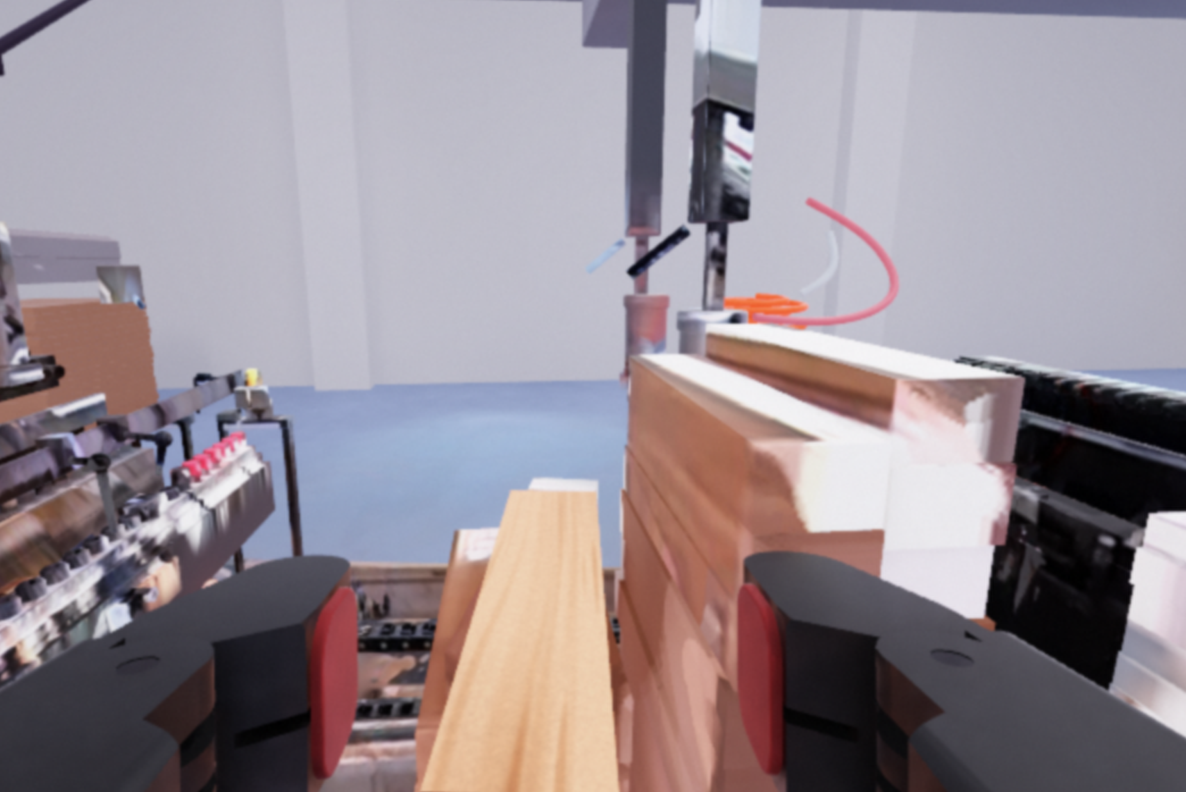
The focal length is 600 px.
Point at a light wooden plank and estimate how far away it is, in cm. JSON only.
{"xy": [556, 769], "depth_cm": 13.3}
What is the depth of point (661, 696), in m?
0.275
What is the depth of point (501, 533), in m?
0.250
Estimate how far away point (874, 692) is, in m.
0.108
